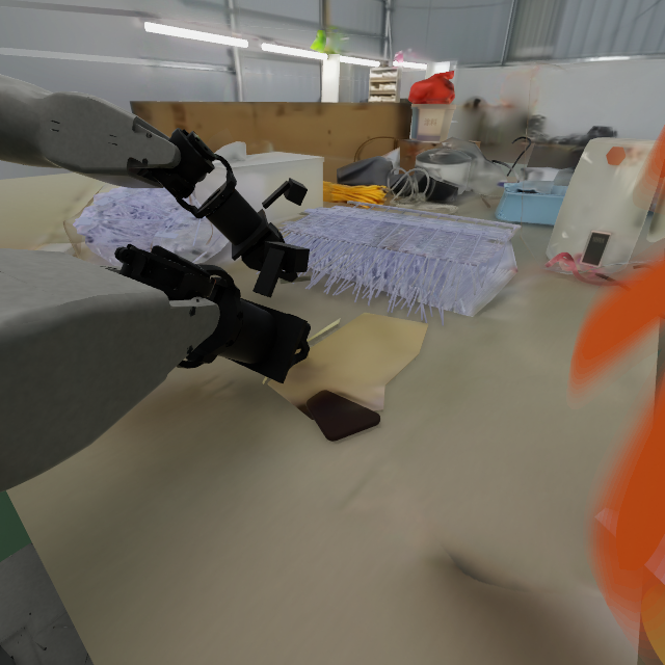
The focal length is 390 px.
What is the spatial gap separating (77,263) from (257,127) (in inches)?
44.17

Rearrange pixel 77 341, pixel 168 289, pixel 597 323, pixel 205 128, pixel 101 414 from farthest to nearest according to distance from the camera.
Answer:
pixel 205 128 > pixel 597 323 > pixel 168 289 > pixel 101 414 > pixel 77 341

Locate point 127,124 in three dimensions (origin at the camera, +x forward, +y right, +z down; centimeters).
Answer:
(45.5, -24.1, -24.5)

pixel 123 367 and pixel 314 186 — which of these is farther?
pixel 314 186

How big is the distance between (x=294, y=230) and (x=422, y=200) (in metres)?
0.709

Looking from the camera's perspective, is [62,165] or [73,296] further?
[62,165]

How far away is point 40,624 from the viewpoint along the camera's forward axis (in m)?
0.650

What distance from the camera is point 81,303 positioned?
0.179m

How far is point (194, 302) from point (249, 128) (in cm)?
109.4

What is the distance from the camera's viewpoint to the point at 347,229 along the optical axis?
753 millimetres

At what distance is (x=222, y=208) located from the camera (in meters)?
0.513

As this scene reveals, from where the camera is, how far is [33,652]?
0.619 meters

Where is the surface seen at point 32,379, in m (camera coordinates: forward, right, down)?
(0.167, -0.129, 0.020)

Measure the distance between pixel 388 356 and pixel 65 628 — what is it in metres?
0.708

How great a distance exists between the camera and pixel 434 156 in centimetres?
134.9

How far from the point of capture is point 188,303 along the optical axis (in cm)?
25.7

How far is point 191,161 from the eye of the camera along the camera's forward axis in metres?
0.479
